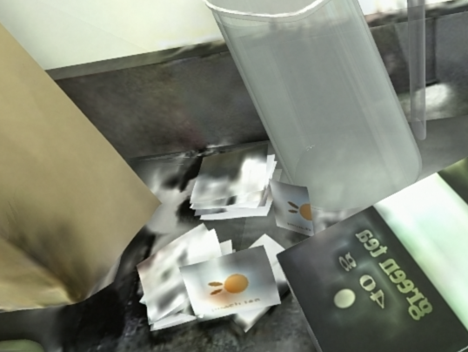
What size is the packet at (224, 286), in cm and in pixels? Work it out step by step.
Physical span: about 5.6 cm
Opposite edges: (188, 296), (273, 273)
Span in pixels = sqrt((273 - 188)^2 + (296 - 273)^2) = 88 px
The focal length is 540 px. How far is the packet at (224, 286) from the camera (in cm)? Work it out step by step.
Distance = focal length * physical span / span in pixels = 540 * 5.6 / 88 = 34.4 cm
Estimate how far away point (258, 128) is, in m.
0.479
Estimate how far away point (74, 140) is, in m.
0.362
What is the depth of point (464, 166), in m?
0.290
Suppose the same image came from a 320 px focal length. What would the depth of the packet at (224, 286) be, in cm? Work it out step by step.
Distance = focal length * physical span / span in pixels = 320 * 5.6 / 88 = 20.4 cm
